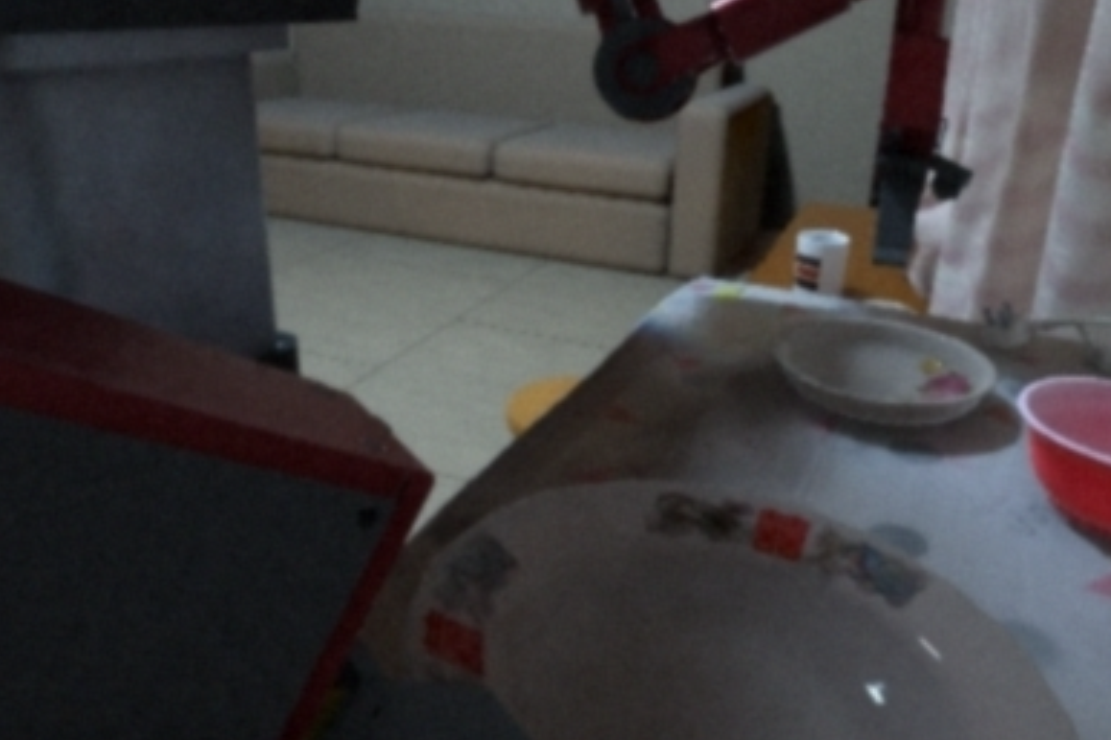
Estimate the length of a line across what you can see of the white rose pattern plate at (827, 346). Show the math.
True size ~ 14.5 cm
Edges: (777, 359), (995, 383)
Size in the image = sqrt((995 - 777)**2 + (383 - 359)**2) = 219 px
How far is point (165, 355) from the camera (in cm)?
15.2
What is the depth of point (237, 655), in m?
0.15
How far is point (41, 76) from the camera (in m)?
0.39
